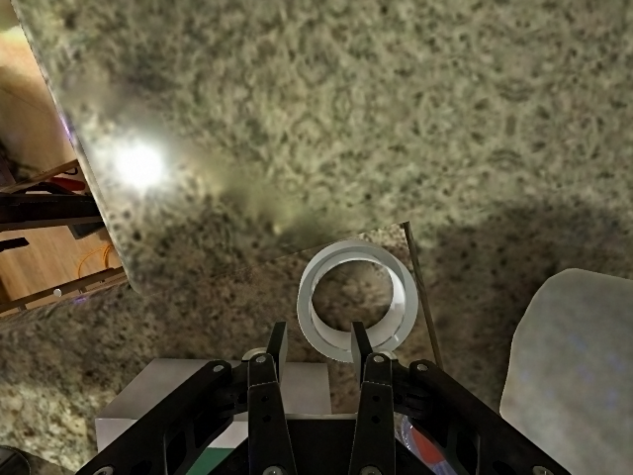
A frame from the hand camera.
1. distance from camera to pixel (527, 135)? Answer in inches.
It's about 8.5in away.
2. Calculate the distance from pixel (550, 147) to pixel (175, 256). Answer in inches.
About 13.4in apart.
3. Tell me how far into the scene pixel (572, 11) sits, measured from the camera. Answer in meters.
Depth: 0.202m.
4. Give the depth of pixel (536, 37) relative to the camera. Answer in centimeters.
It's 20.4cm away.
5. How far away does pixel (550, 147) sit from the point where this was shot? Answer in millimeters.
217mm or so.
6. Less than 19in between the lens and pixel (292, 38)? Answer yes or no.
yes
